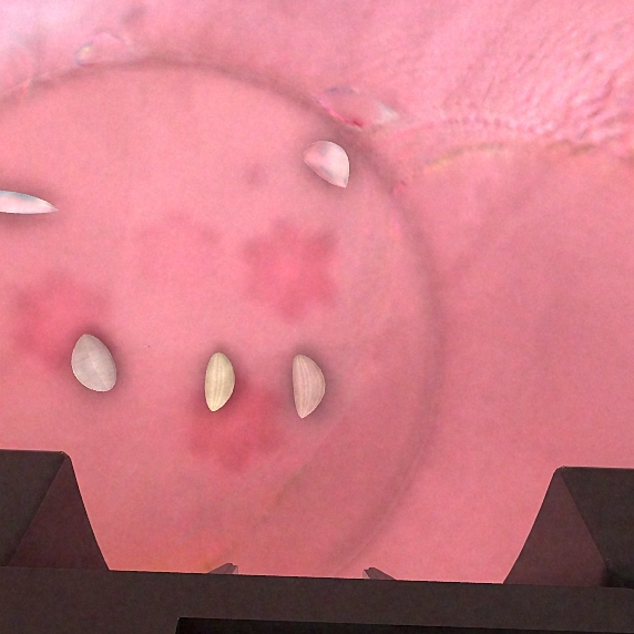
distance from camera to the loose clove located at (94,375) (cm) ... 28
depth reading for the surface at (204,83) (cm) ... 29
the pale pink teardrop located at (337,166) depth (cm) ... 28
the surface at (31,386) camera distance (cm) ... 29
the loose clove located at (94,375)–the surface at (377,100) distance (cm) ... 15
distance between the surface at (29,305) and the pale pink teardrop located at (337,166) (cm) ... 13
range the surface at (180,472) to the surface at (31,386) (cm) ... 7
